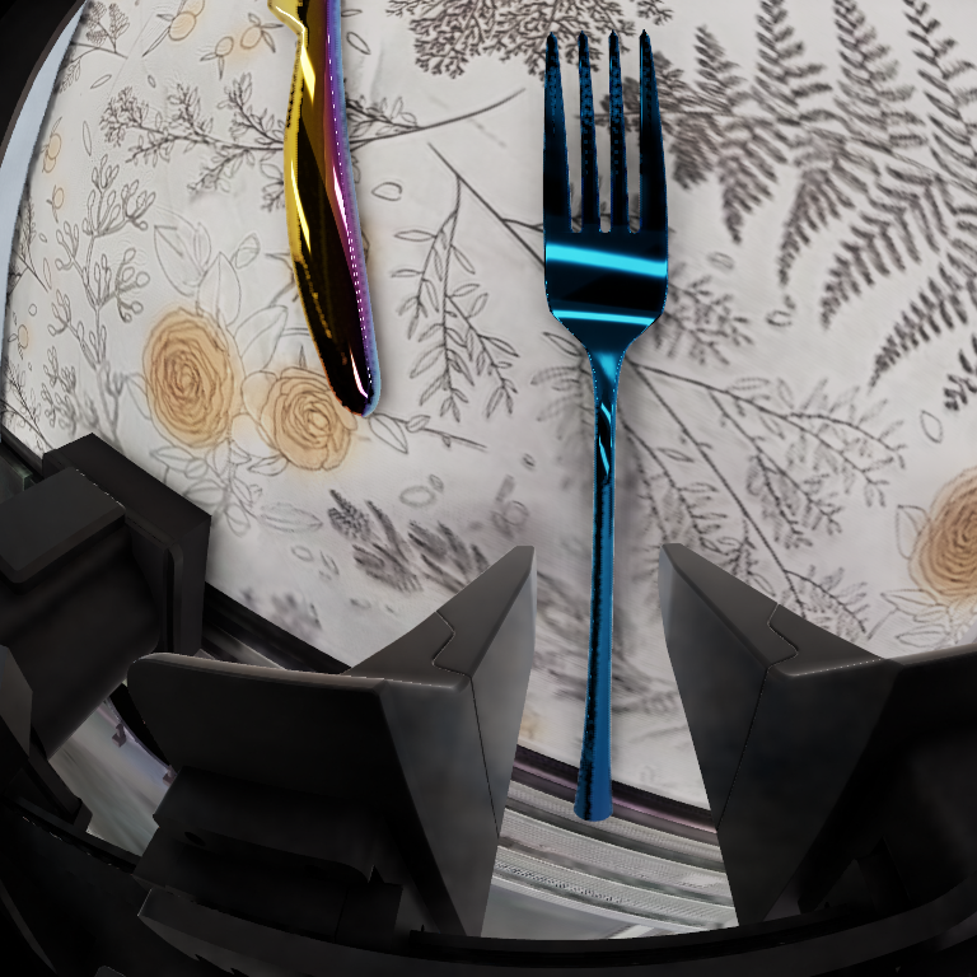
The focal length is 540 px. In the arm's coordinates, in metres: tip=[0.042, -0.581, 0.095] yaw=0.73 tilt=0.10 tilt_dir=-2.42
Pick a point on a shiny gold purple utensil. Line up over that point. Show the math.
Shiny gold purple utensil: pixel (318, 141)
Spot straight below the gripper: (598, 554)
Offset right in the image: about -0.059 m
Offset up in the image: about 0.093 m
Image right, in the arm's axes = (cos(yaw), sin(yaw)) = (cos(0.73), sin(0.73)) = (0.745, 0.667)
Image up, in the arm's axes = (-sin(yaw), cos(yaw)) = (-0.667, 0.745)
Move = offset right * image right + offset up * image up = -0.059 * (0.745, 0.667) + 0.093 * (-0.667, 0.745) = (-0.106, 0.030) m
Goal = tip + move = (0.042, -0.581) + (-0.106, 0.030) = (-0.064, -0.551) m
Distance to move = sqrt((-0.106)^2 + 0.030^2) = 0.110 m
Lined up to begin with (within 0.02 m)? 0.110 >= 0.02, so no
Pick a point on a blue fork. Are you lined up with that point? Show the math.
Blue fork: pixel (632, 290)
Spot straight below the gripper: (598, 554)
Offset right in the image: about 0.006 m
Offset up in the image: about 0.056 m
Image right, in the arm's axes = (cos(yaw), sin(yaw)) = (cos(0.73), sin(0.73)) = (0.745, 0.667)
Image up, in the arm's axes = (-sin(yaw), cos(yaw)) = (-0.667, 0.745)
Move = offset right * image right + offset up * image up = 0.006 * (0.745, 0.667) + 0.056 * (-0.667, 0.745) = (-0.033, 0.046) m
Goal = tip + move = (0.042, -0.581) + (-0.033, 0.046) = (0.009, -0.535) m
Distance to move = sqrt((-0.033)^2 + 0.046^2) = 0.057 m
Lined up (within 0.02 m)? 0.057 >= 0.02, so no
